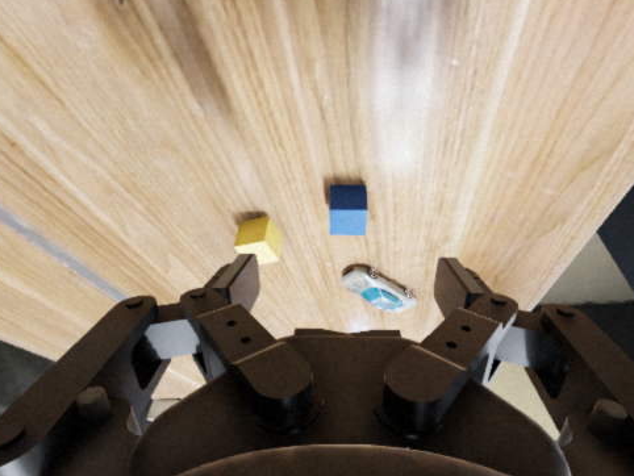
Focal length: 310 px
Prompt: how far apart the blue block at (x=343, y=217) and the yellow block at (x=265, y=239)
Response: about 6 cm

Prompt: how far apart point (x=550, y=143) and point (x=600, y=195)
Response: about 7 cm

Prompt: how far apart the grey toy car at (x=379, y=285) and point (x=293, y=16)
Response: about 21 cm

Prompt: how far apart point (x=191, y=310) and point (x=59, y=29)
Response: about 16 cm

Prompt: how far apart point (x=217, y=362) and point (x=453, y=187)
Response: about 19 cm

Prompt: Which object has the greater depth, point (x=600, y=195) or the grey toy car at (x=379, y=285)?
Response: the grey toy car at (x=379, y=285)

